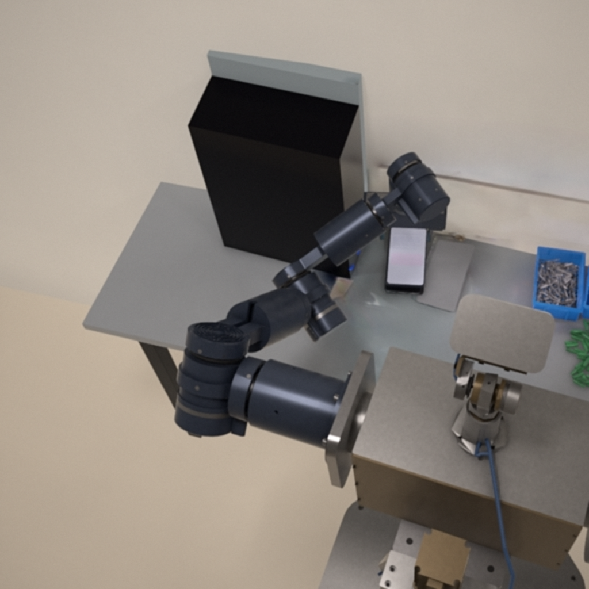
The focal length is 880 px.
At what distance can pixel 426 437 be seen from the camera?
112.6 centimetres

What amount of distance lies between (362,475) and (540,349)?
326 millimetres

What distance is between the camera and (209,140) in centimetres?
165.1

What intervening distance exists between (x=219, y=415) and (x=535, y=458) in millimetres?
453

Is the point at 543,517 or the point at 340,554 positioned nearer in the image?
the point at 543,517

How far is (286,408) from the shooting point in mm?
1230

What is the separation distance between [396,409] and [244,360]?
25.0 cm

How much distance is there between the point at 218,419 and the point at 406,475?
0.312 metres

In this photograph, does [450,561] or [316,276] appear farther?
[316,276]

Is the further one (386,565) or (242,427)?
(242,427)

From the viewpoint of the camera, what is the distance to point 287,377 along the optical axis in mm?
1247

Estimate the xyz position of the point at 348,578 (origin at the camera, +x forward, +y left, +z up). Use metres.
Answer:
(1.912, -0.118, -0.618)

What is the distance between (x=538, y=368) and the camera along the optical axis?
975 mm

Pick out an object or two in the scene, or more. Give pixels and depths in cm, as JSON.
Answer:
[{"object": "black phone", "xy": [397, 290], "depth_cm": 185.8}, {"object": "blue bin", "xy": [575, 259], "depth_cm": 183.2}, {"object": "black computer case", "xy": [290, 186], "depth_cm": 168.5}]

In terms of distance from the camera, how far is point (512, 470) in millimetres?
1092

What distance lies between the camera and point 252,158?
1.651 metres

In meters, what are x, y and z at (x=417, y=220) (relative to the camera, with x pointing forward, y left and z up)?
(1.515, -0.212, 0.127)

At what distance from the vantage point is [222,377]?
1.268m
